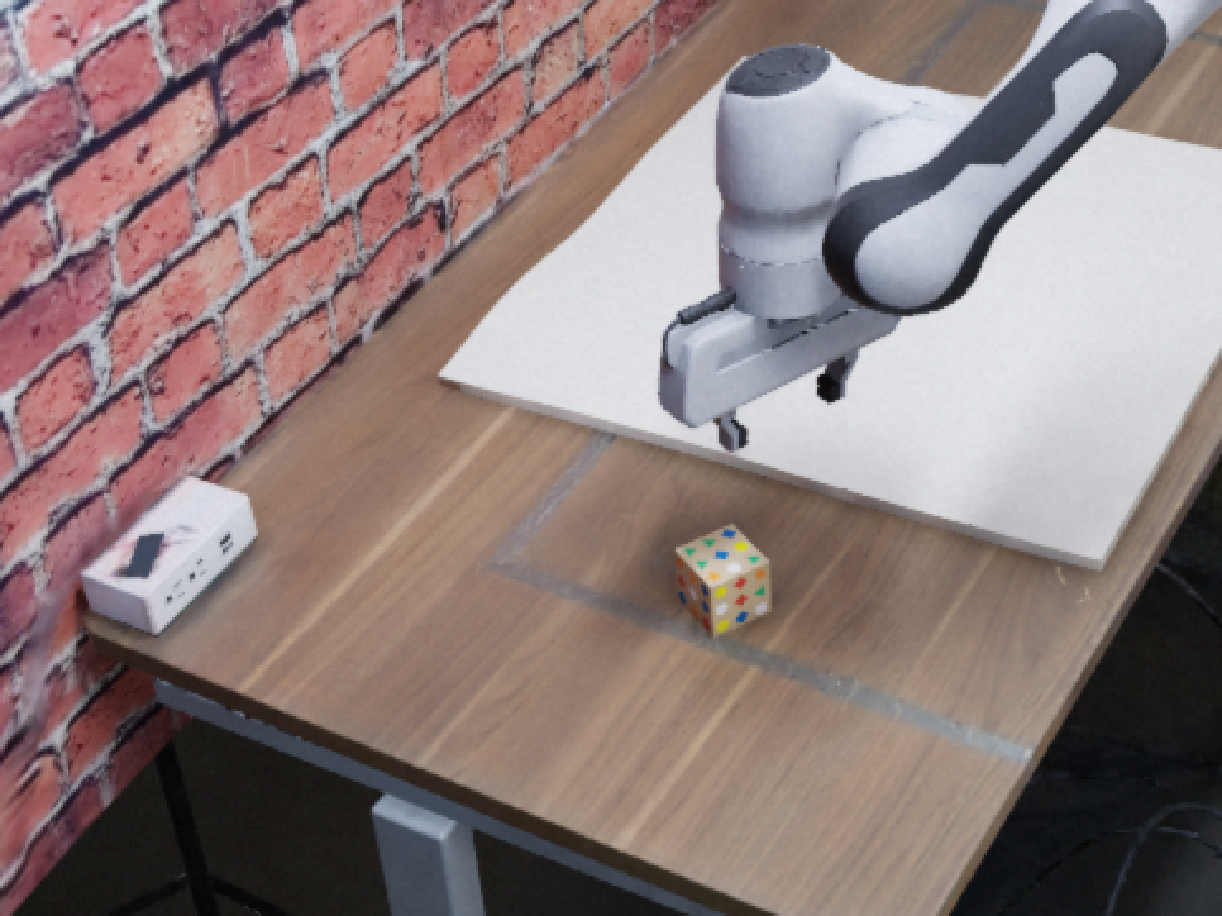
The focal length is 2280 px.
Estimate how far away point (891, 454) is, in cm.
190.6
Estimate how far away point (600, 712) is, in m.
1.727
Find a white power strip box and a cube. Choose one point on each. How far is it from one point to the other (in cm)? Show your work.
White power strip box: at (132, 575), depth: about 182.8 cm
Cube: at (722, 598), depth: about 175.5 cm
Gap across the image: about 46.6 cm
Depth gap = 182.8 - 175.5 = 7.3 cm
Straight-line distance = sqrt(gap across the image^2 + depth gap^2) = sqrt(46.6^2 + 7.3^2) = 47.2 cm
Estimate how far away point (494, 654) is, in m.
1.787
